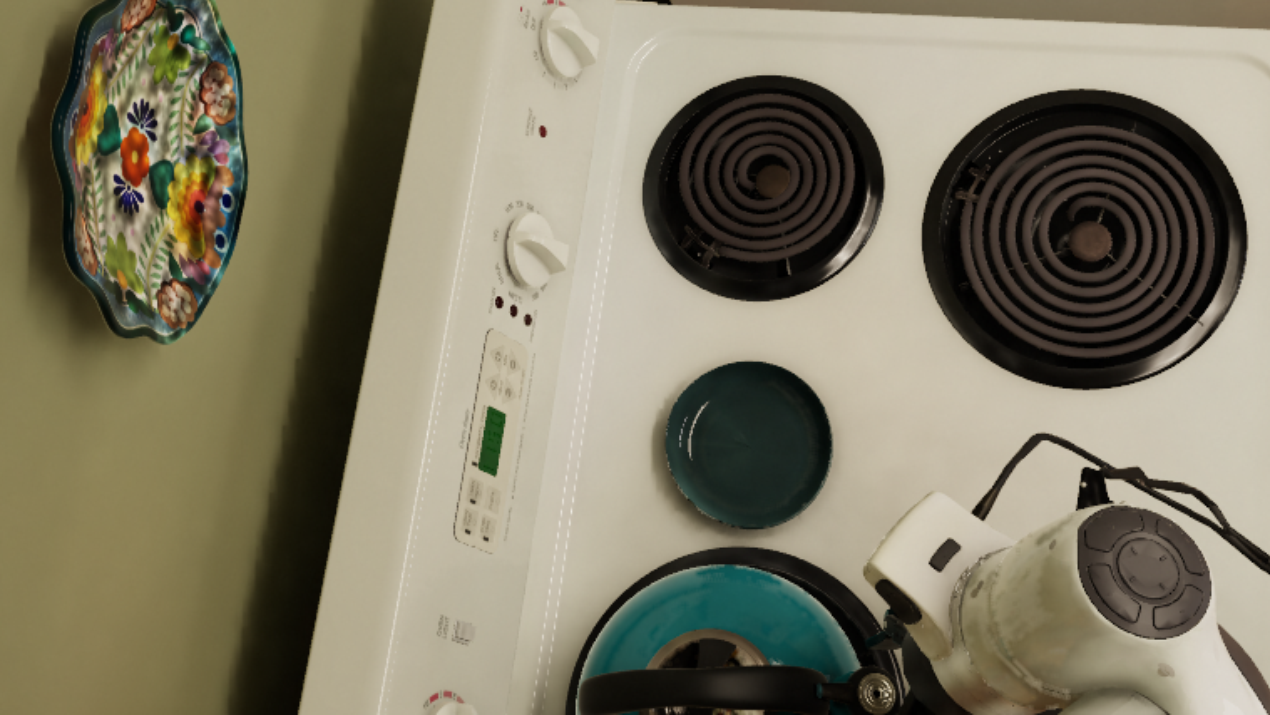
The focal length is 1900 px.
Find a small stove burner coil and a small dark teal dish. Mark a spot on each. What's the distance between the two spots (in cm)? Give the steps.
Small stove burner coil: pixel (777, 185), depth: about 150.6 cm
Small dark teal dish: pixel (763, 431), depth: about 144.1 cm
Gap in the image plane: about 18.9 cm
Depth gap = 150.6 - 144.1 = 6.5 cm
Total distance = sqrt(gap in the image plane^2 + depth gap^2) = sqrt(18.9^2 + 6.5^2) = 20.0 cm
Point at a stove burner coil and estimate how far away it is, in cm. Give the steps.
Position in the image: (1081, 241)
Opposite edges: (962, 252), (1214, 231)
Span in pixels = sqrt((1214 - 962)^2 + (252 - 231)^2) = 253 px
Physical span: about 19.2 cm
Depth = focal length * physical span / span in pixels = 1900 * 19.2 / 253 = 144.2 cm
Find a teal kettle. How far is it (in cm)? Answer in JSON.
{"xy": [718, 595], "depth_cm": 129.4}
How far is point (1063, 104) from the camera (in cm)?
150.4
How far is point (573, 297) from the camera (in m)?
1.499
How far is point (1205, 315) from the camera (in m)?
1.427
